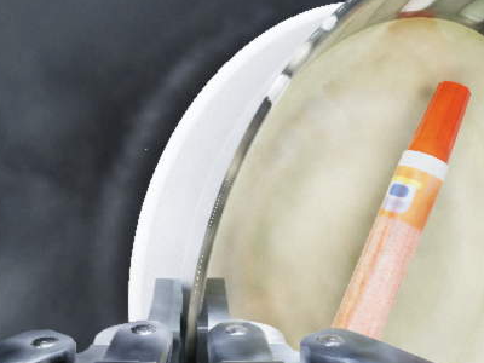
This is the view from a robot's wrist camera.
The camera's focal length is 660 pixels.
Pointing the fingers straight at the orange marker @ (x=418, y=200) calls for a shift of 8cm right and 2cm up.
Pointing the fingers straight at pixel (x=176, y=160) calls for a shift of 0cm left and 4cm up.
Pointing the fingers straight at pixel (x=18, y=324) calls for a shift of 5cm left and 1cm down.
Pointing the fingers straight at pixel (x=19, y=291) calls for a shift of 5cm left and 0cm up.
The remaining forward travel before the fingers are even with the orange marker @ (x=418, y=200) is 5cm.
